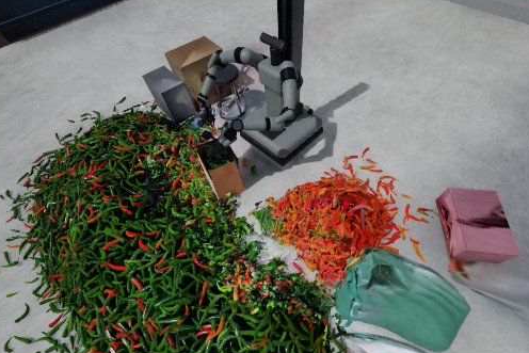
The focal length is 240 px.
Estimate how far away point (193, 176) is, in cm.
176.3
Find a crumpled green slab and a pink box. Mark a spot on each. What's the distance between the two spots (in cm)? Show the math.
Crumpled green slab: at (391, 289), depth ≈ 121.9 cm
Pink box: at (480, 223), depth ≈ 137.6 cm
Difference in the image plane ≈ 67.9 cm
Depth difference = 137.6 - 121.9 = 15.7 cm
Distance = √(difference in the image plane² + depth difference²) = √(67.9² + 15.7²) = 69.7 cm
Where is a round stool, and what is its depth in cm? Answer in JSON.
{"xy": [227, 75], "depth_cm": 181.1}
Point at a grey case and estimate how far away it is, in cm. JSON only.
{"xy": [179, 105], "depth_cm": 197.4}
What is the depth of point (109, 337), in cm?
116.3
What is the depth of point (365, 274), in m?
1.318
